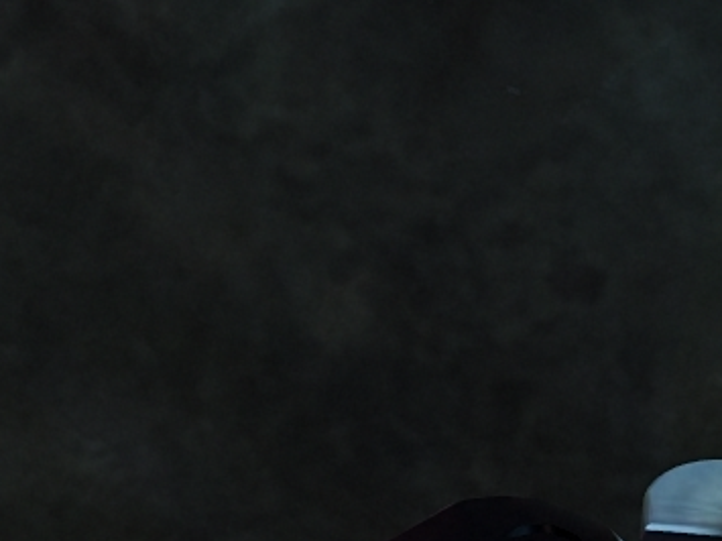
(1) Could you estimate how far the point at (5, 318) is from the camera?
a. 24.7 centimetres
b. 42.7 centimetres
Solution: a
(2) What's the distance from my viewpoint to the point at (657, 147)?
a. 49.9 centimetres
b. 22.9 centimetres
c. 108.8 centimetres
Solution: b
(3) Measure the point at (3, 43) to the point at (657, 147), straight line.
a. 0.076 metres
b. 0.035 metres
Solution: a
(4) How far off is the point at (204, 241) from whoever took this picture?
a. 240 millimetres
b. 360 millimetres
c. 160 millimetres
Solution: a
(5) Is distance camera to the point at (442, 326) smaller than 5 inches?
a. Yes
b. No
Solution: b
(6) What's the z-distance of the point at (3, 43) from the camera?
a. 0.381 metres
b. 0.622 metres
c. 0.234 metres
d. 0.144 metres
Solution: c
